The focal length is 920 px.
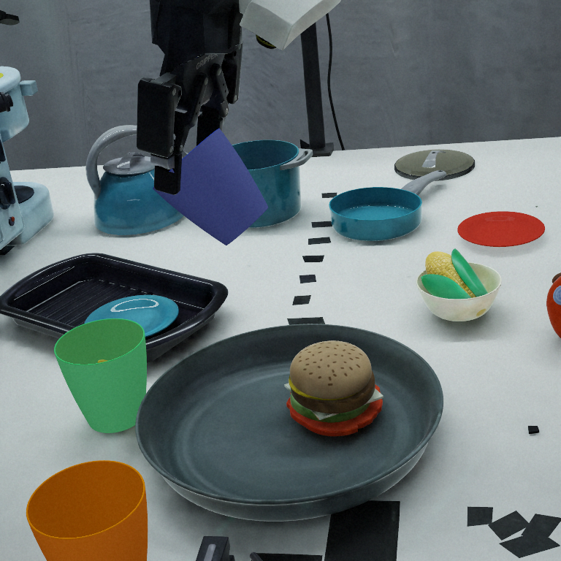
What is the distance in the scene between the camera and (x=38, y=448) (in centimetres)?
79.5

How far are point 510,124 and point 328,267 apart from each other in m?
0.861

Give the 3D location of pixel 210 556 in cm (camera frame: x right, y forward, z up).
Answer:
(-4.2, 56.0, -16.7)

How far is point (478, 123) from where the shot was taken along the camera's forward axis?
5.888ft

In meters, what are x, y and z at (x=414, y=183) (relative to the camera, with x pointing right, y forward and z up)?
(0.173, 1.191, 0.125)

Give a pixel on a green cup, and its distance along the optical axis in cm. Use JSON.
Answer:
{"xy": [120, 397], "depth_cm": 78.0}

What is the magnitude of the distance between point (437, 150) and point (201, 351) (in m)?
0.598

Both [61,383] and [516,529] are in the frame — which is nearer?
[516,529]

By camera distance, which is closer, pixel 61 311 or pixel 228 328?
pixel 228 328

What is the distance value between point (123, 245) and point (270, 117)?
0.759 meters

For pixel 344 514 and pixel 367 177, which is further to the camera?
pixel 367 177

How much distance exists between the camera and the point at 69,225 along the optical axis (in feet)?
4.117

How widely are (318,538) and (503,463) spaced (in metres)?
0.159

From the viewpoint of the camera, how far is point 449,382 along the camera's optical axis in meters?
0.817

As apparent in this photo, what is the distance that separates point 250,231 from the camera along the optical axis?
116.6cm

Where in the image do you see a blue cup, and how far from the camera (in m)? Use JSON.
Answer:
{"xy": [228, 187], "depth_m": 0.769}

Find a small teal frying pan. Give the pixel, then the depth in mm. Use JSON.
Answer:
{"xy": [353, 220], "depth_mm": 1091}

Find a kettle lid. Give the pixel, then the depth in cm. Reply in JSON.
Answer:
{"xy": [134, 166], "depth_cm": 120.1}

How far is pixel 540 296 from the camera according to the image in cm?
93.8

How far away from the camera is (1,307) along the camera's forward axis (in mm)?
983

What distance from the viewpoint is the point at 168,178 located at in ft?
2.487
